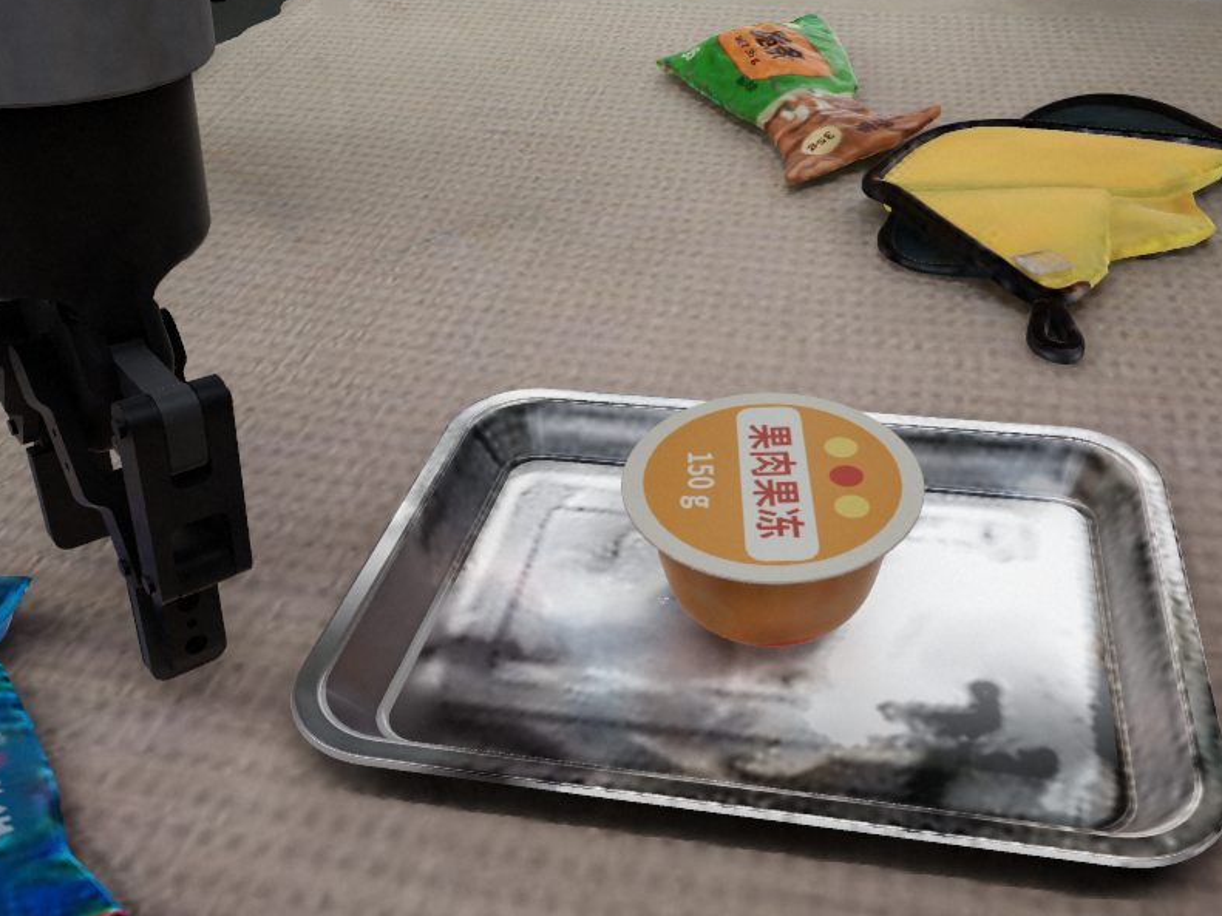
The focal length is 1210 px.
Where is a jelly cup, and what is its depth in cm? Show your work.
Pixel: (746, 478)
Edge pixels: (649, 431), (875, 579)
Span in the image = sqrt((875 - 649)^2 + (579 - 431)^2) = 270 px
Real span: about 8.3 cm
Distance from the camera = focal length * real span / span in the image = 1210 * 8.3 / 270 = 37.2 cm
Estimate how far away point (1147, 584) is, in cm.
36.8
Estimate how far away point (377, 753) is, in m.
0.320
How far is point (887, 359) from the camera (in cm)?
49.9
